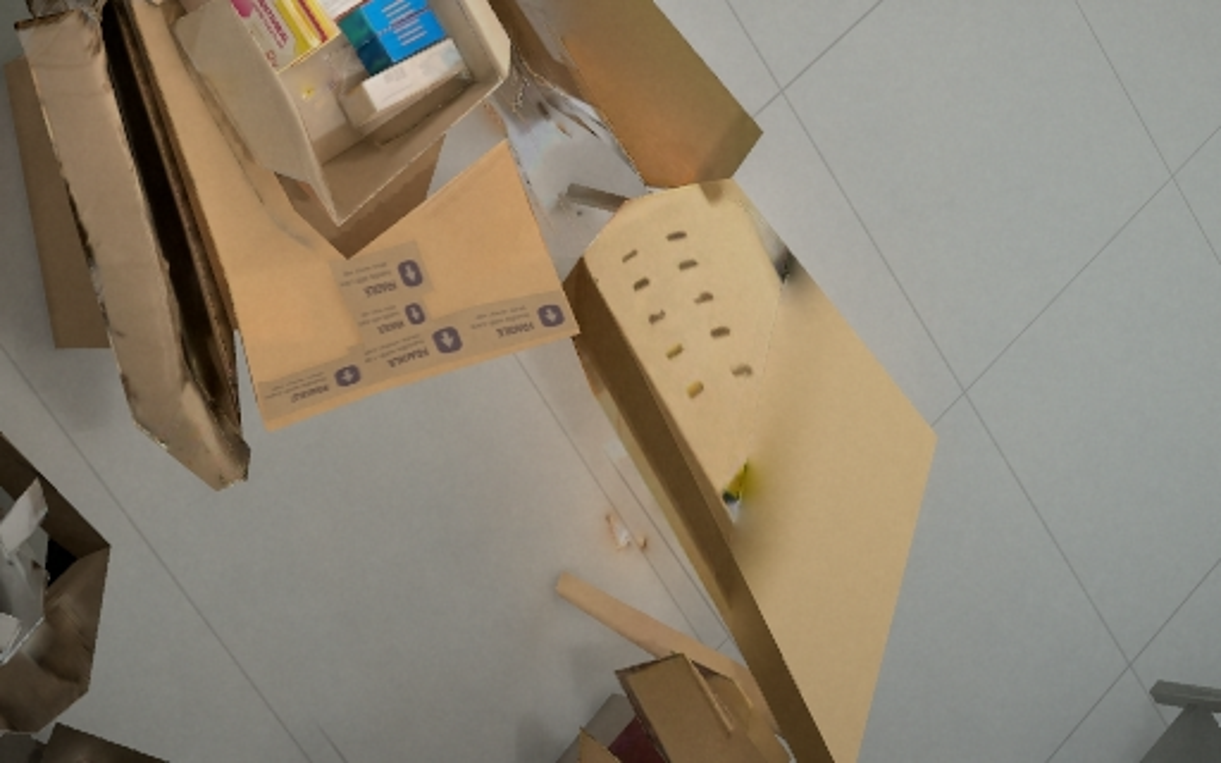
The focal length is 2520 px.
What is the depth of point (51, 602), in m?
3.080
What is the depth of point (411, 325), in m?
2.918
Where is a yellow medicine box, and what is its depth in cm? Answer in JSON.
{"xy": [320, 15], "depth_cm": 286.9}
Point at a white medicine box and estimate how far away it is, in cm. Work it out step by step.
Location: (373, 101)
Opposite edges: (347, 111), (459, 53)
Span in pixels = sqrt((459 - 347)**2 + (111 - 53)**2) = 126 px
Physical span ~ 15.4 cm
Distance from the camera = focal length * physical span / span in pixels = 2520 * 15.4 / 126 = 308.0 cm
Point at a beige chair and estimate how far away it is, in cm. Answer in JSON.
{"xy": [814, 542], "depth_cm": 338.2}
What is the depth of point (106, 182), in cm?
282.4
